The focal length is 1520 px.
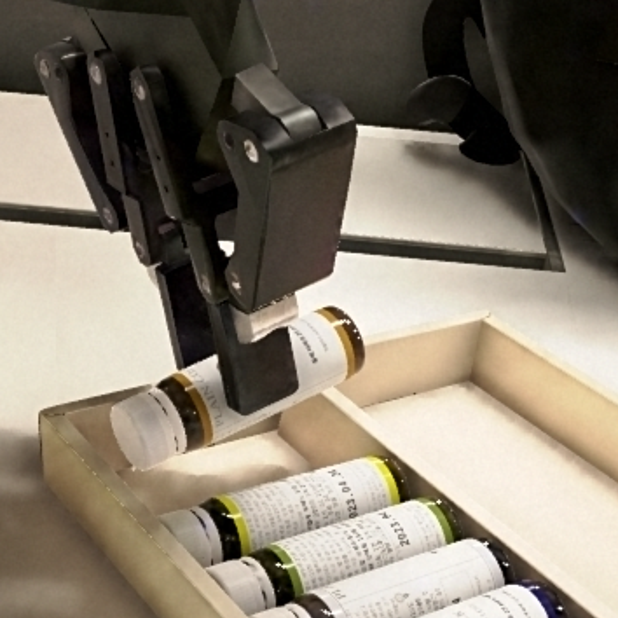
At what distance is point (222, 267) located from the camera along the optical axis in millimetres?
418

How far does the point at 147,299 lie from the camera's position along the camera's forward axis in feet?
1.998

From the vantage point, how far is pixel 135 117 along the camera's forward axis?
16.86 inches

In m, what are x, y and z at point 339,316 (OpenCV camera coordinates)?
(0.009, 0.003, 0.472)

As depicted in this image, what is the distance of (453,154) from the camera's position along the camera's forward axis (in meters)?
0.790

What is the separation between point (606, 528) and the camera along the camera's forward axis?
483mm

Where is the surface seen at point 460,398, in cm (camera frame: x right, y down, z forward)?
(5.5, 3.3, 55.2)

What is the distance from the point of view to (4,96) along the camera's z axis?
81.3cm

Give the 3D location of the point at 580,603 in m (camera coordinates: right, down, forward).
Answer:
(0.073, 0.079, 0.405)

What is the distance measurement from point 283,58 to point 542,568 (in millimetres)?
466

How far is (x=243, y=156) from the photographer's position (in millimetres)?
376

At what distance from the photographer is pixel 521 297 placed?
2.102 ft

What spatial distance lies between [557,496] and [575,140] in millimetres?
233

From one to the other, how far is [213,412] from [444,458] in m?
0.101

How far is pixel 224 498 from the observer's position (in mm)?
436
